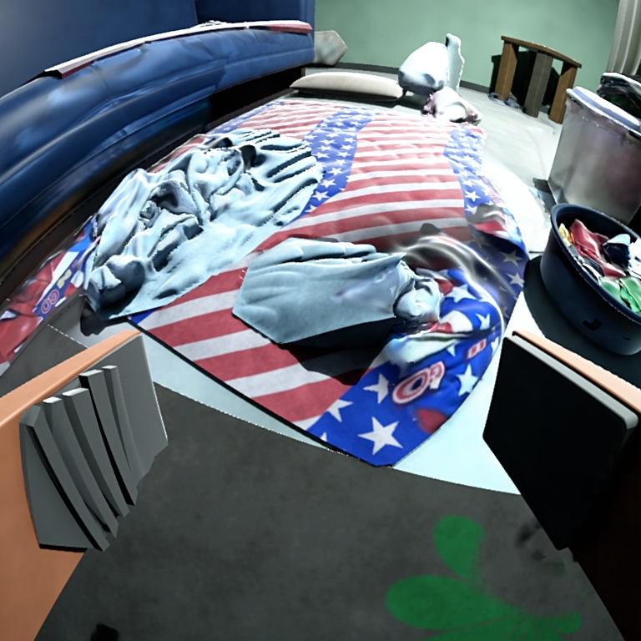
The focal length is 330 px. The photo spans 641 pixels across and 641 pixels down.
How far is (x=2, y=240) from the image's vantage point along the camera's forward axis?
1.125ft

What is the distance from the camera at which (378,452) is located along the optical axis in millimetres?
255

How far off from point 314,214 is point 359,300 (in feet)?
0.810

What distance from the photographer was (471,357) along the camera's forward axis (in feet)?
0.957

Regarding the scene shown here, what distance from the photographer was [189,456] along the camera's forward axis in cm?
25.1

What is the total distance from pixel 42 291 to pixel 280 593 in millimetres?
513

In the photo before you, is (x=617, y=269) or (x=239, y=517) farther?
(x=617, y=269)

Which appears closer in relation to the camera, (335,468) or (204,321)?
(335,468)

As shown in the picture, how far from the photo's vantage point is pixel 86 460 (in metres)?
0.037

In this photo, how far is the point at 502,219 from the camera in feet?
1.536

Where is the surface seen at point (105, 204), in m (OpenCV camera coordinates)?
(-0.380, -0.206, 0.466)

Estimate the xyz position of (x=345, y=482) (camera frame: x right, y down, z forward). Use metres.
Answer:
(0.021, 0.131, 0.241)

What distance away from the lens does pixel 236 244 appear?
0.415 metres

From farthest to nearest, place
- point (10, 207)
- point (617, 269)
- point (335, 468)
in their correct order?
point (617, 269) → point (10, 207) → point (335, 468)

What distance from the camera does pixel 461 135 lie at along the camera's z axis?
2.583ft

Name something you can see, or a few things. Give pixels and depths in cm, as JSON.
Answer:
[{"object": "dark round container", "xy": [564, 278], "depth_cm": 33.6}, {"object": "flag print blanket", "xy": [441, 229], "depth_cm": 46.4}]

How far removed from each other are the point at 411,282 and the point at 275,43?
39.53 inches

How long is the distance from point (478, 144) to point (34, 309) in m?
1.073
